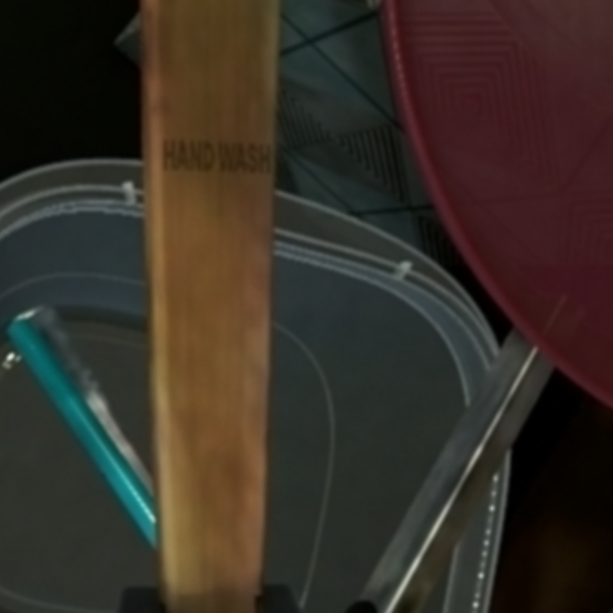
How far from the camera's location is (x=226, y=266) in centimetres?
16.9

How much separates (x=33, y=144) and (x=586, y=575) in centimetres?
21.8

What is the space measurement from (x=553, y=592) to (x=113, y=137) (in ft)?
0.660

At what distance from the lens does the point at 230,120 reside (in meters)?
0.169

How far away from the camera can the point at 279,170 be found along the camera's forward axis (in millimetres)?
351

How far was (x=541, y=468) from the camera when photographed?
414 millimetres

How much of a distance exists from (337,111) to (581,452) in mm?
184

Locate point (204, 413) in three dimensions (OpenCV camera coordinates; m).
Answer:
(-0.015, 0.016, 0.168)

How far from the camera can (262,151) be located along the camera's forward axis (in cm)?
17.1

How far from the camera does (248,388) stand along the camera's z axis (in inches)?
6.73

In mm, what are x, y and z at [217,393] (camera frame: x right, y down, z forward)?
(-13, 13, 169)

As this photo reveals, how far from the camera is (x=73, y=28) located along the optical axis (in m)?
0.338

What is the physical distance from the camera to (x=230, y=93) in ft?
0.553
